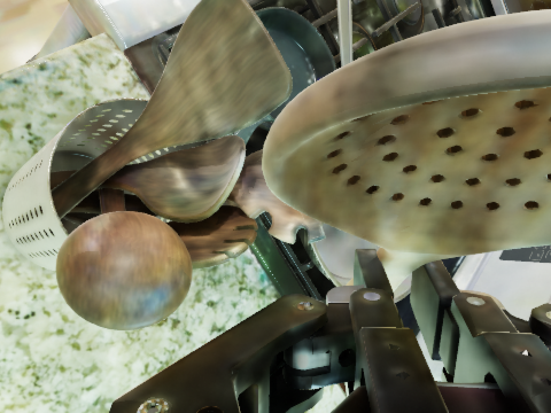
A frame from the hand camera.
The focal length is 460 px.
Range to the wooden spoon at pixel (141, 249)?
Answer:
25.5 centimetres.
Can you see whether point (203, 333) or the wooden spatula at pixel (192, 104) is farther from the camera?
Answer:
Point (203, 333).
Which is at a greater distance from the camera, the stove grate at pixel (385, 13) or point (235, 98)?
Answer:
The stove grate at pixel (385, 13).
